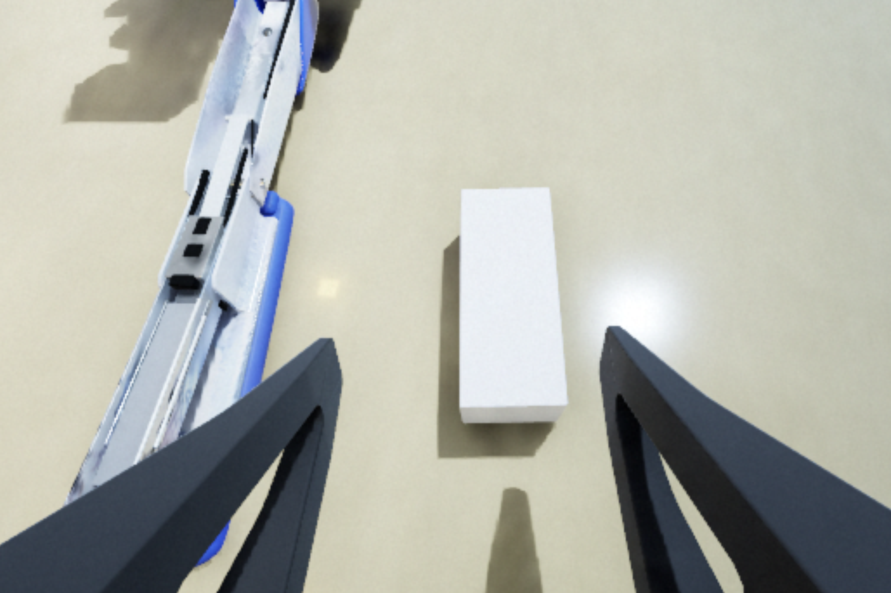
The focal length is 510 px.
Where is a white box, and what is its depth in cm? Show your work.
Pixel: (501, 274)
Opposite edges: (513, 189), (513, 422)
Apparent span = 422 - 189 = 233 px
Actual span ~ 7.7 cm
Depth = focal length * actual span / apparent span = 510 * 7.7 / 233 = 16.9 cm
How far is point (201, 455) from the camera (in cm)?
6.8
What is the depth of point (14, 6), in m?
0.256
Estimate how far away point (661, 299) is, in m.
0.183
